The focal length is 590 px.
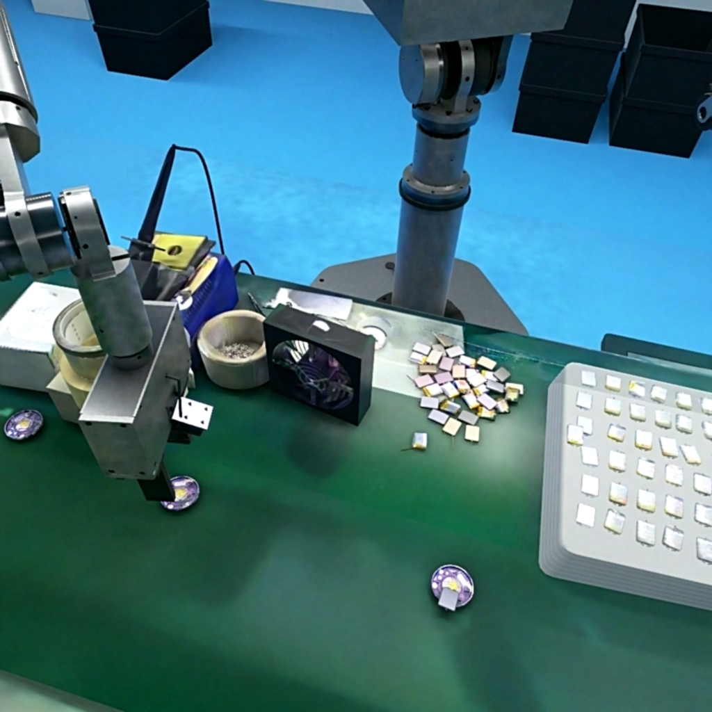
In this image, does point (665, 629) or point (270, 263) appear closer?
point (665, 629)

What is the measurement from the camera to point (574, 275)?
2151 mm

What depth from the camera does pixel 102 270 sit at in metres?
0.425

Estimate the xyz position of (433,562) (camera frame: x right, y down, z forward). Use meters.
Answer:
(0.083, 0.221, 0.635)

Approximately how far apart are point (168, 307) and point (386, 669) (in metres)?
0.397

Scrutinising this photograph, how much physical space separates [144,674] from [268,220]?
1.969 meters

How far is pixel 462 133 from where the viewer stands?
1.138 metres

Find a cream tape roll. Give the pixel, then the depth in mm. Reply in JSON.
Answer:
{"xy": [87, 352], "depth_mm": 615}

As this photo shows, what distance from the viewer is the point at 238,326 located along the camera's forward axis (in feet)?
2.695

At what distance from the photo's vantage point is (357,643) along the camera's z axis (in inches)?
22.71

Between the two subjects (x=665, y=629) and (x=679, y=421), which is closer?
(x=665, y=629)

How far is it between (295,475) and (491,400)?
0.893ft

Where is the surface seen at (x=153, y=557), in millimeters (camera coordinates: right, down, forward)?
(-214, 214, 629)

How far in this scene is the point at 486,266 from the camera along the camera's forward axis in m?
2.172

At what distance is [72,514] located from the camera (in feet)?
2.168

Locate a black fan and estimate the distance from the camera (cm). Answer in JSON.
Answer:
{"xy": [341, 377], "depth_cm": 72.7}

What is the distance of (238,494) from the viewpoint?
0.683 m

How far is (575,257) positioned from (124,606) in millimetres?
2036

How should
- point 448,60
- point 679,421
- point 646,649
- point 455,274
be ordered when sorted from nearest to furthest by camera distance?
point 646,649
point 679,421
point 448,60
point 455,274
